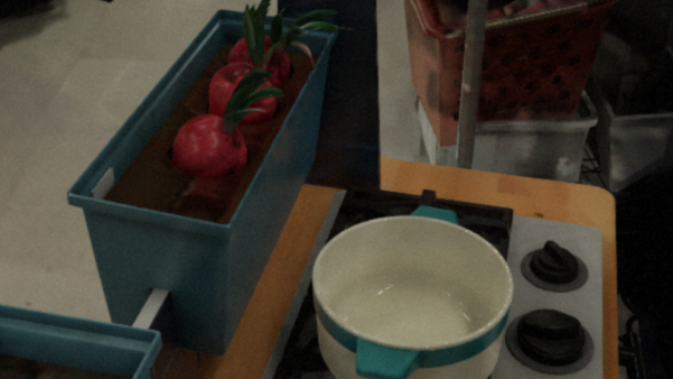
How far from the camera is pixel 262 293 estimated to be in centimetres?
71.9

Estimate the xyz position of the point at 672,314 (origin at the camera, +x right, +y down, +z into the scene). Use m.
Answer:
(0.477, 0.177, 1.361)

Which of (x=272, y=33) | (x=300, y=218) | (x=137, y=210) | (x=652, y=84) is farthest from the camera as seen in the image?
(x=652, y=84)

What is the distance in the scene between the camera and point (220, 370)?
65.3cm

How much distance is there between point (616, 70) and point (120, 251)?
3.864 ft

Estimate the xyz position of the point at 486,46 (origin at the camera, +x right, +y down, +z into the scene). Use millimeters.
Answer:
(225, -214, 1422)

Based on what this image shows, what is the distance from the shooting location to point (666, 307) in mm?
1382

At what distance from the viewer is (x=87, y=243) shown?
1687mm

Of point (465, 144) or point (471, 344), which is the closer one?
point (471, 344)

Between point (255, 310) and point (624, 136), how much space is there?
3.276 feet

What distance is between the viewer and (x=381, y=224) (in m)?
0.64

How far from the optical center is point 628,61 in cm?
152.3

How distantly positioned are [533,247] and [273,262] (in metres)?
0.20

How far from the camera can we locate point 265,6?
24.74 inches

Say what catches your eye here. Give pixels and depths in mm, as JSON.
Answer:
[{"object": "stove knob", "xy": [566, 271], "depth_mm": 704}, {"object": "white pot", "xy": [401, 319], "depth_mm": 638}, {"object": "radish", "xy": [212, 156], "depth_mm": 584}]

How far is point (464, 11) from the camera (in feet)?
4.77

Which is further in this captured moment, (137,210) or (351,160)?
(351,160)

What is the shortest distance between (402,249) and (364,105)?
6.65 inches
